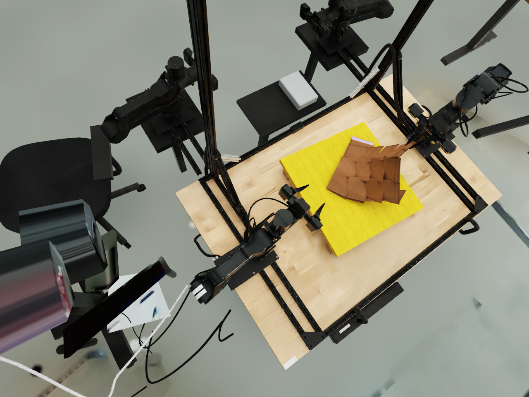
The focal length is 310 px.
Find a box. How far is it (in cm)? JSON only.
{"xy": [292, 87], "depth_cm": 145.1}
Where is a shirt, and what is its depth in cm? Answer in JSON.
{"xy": [358, 184], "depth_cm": 117.7}
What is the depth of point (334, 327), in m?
1.133
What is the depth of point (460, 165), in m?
1.445
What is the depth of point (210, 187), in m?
1.277
